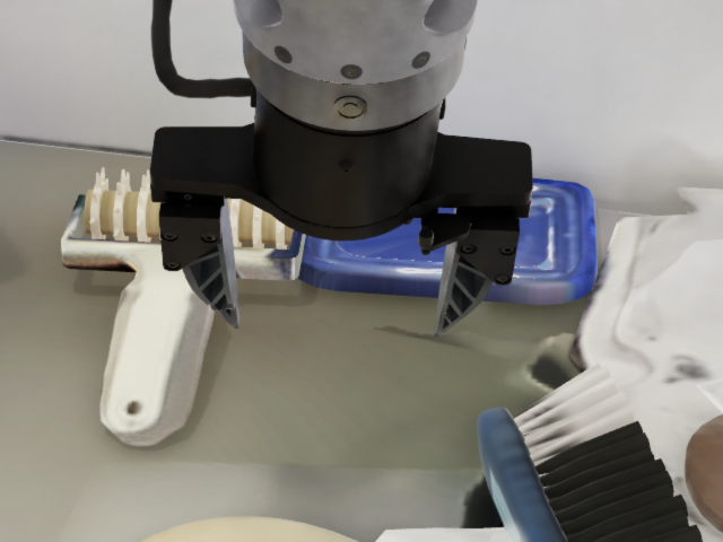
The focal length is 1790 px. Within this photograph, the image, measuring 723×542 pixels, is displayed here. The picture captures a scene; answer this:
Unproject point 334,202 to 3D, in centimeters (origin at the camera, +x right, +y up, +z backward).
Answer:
(-0.9, 2.4, -63.6)

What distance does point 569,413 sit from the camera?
75.4cm

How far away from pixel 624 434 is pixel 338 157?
19.4 centimetres

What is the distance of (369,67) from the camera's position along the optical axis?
56.9cm

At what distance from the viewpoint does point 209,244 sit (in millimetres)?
681

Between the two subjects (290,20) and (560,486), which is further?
(560,486)

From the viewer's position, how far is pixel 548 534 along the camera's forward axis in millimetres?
694

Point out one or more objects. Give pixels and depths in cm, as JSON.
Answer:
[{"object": "white spiked dough roller", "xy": [174, 341], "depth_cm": 83.1}]

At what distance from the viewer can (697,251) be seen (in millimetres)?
862

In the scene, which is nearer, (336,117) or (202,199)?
(336,117)

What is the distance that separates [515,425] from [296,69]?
0.777 feet

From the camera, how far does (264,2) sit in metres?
0.580

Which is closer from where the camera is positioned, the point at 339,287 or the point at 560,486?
the point at 560,486

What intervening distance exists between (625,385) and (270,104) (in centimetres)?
28.3

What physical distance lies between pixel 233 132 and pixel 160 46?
0.050 metres

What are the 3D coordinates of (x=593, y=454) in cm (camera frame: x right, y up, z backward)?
(9.4, -7.5, -72.8)

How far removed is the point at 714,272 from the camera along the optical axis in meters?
0.854

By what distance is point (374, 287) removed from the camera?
2.980ft
